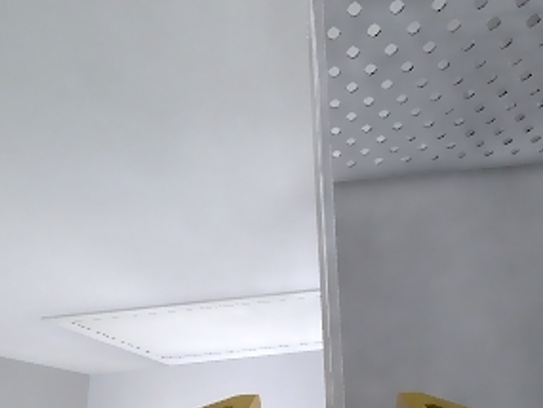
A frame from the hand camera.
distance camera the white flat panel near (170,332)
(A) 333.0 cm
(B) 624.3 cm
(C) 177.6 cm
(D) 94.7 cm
(C) 177.6 cm
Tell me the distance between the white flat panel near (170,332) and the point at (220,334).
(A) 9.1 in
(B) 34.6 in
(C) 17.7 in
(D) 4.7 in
(A) 9.1 in
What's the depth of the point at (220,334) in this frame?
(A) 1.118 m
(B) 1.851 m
(B) 1.851 m
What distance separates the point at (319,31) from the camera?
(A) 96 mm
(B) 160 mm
(B) 160 mm
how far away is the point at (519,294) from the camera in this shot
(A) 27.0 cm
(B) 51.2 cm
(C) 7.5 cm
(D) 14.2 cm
(A) 27.0 cm
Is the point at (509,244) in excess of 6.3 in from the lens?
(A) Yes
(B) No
(A) Yes
